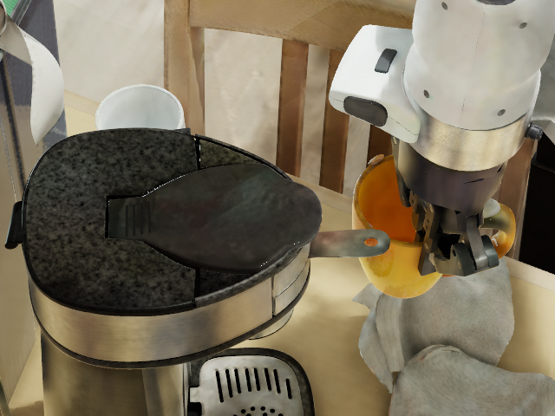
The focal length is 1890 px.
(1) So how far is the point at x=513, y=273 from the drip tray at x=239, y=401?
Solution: ~0.27 metres
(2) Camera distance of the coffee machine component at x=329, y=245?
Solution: ~1.31 metres
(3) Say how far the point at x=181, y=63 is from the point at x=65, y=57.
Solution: ~1.09 metres
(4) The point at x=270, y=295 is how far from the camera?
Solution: ~1.28 metres
